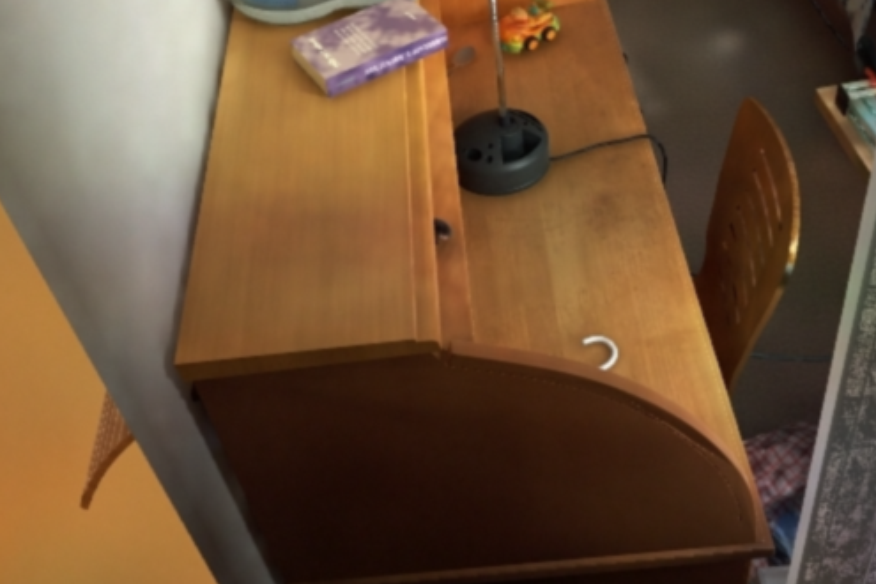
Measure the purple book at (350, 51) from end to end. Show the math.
Actual size ~ 17.0 cm
Edges: (304, 71), (433, 16)
Size in pixels = sqrt((433 - 304)**2 + (71 - 16)**2) = 140 px
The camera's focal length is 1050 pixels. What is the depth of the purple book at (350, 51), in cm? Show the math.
Distance from the camera = focal length * actual size / size in pixels = 1050 * 17.0 / 140 = 127.5 cm
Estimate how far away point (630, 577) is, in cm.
127.5
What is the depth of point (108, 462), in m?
1.15
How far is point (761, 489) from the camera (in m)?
2.04
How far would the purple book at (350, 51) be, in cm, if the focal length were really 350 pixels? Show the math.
Distance from the camera = focal length * actual size / size in pixels = 350 * 17.0 / 140 = 42.5 cm
